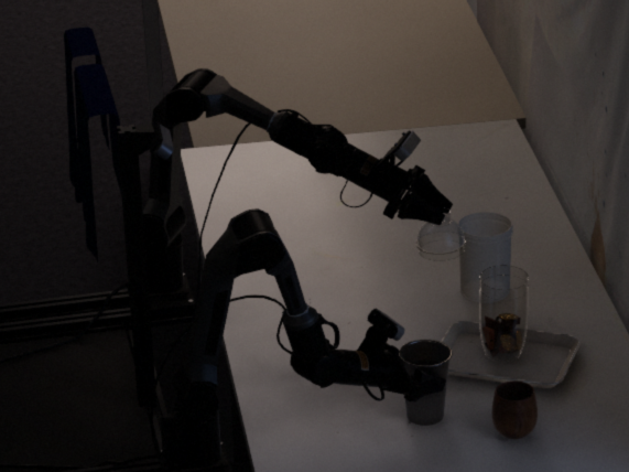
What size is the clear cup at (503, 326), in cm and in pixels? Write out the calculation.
Real size: about 16.9 cm
Endpoints: (503, 264), (503, 361)
Apparent size = 361 - 264 = 97 px
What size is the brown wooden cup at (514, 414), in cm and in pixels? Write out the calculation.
Real size: about 9.8 cm
Endpoints: (514, 380), (514, 438)
Apparent size = 438 - 380 = 58 px
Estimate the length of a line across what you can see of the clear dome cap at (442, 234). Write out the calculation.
Real size: about 7.8 cm
Endpoints: (418, 234), (463, 234)
Apparent size = 463 - 418 = 45 px
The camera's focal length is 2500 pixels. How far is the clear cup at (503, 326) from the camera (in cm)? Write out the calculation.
Depth = focal length * real size / apparent size = 2500 * 16.9 / 97 = 435.6 cm
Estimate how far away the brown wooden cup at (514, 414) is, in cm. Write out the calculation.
Depth = focal length * real size / apparent size = 2500 * 9.8 / 58 = 422.4 cm
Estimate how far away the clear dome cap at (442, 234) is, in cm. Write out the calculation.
Depth = focal length * real size / apparent size = 2500 * 7.8 / 45 = 433.3 cm
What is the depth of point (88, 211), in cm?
512.5
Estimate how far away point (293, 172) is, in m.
5.052
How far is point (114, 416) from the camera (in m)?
4.268
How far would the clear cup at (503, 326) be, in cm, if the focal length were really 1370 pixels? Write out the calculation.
Depth = focal length * real size / apparent size = 1370 * 16.9 / 97 = 238.7 cm
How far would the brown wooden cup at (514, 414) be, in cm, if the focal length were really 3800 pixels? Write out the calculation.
Depth = focal length * real size / apparent size = 3800 * 9.8 / 58 = 642.1 cm
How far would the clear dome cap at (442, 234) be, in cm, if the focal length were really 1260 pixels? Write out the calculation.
Depth = focal length * real size / apparent size = 1260 * 7.8 / 45 = 218.4 cm
